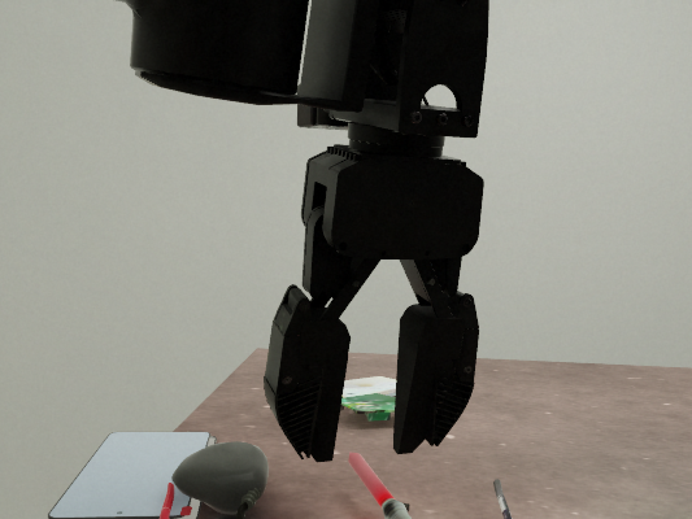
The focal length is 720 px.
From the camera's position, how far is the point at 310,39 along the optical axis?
369 mm

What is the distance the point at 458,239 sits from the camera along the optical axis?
0.37 m

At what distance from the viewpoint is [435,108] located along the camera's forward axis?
324mm

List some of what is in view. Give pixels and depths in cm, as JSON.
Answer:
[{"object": "test probe", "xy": [375, 488], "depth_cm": 41.2}, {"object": "dark grey corded teardrop", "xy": [220, 472], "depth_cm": 41.2}, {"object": "green circuit board", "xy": [384, 405], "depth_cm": 60.8}]

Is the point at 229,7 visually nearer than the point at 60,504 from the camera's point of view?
Yes

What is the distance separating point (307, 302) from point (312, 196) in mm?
56

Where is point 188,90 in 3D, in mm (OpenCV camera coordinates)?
(-65, -70, 299)

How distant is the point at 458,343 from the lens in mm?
397

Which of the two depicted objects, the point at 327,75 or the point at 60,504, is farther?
the point at 60,504

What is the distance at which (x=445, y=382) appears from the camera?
1.325 feet

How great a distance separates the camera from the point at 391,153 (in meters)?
0.35

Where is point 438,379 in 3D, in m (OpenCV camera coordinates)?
(0.052, 0.067, 0.402)

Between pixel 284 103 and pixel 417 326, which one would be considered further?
pixel 417 326

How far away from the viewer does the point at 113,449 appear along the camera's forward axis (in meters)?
0.51

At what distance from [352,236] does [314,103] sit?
0.223 feet

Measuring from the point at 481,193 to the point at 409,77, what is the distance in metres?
0.08

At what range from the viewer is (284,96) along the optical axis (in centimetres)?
31.0

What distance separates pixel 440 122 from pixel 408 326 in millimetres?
127
